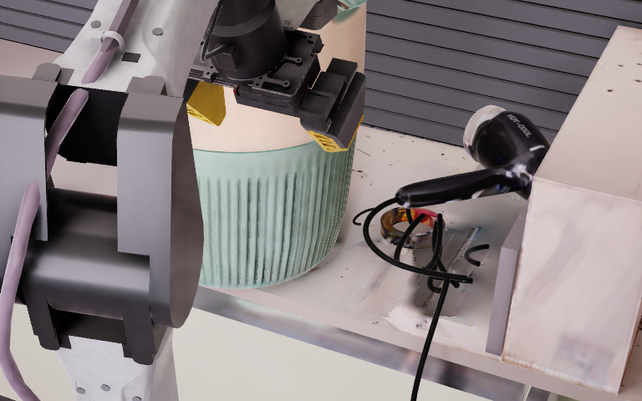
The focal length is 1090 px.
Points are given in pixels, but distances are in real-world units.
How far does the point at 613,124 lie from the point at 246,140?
364 mm

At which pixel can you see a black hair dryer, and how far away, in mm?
[490,131], 1227 mm

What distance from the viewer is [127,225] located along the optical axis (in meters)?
0.513

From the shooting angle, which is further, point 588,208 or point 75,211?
point 588,208

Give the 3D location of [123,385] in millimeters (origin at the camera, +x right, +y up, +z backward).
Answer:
(-107, -100, -586)

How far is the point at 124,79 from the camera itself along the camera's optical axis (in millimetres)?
515

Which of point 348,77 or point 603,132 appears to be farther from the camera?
point 603,132

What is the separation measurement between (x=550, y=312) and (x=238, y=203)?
32.5 cm

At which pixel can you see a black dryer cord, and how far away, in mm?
(430, 273), 1073 mm

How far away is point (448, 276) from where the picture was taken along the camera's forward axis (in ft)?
3.518

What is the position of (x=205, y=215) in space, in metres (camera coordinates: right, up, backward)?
(-0.118, -0.016, -1.104)

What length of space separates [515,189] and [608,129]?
0.152 metres

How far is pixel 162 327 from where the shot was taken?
56.0 cm

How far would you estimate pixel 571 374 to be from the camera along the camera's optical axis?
1.064 metres

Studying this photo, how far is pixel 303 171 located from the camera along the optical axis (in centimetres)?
110.0

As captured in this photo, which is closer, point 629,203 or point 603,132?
point 629,203

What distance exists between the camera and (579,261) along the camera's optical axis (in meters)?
1.002

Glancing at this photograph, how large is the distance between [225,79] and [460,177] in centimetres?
45.5

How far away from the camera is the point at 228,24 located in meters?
0.734
